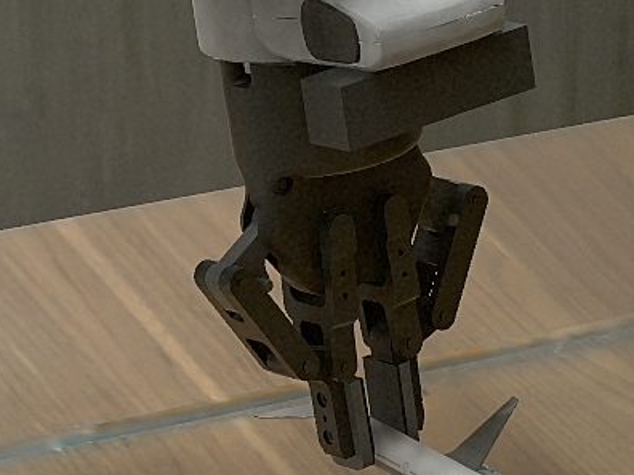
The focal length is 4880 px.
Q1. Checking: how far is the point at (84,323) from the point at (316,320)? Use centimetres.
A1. Estimated: 26 centimetres.

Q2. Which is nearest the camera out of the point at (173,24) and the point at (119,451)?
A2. I'd say the point at (119,451).

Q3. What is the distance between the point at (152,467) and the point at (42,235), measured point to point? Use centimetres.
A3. approx 24 centimetres

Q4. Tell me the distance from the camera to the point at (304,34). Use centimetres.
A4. I'd say 183 centimetres.

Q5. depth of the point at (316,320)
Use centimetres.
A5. Looks like 191 centimetres.

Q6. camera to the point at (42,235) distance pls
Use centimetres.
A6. Somewhere near 224 centimetres.

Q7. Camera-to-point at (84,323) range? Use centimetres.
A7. I'd estimate 215 centimetres.

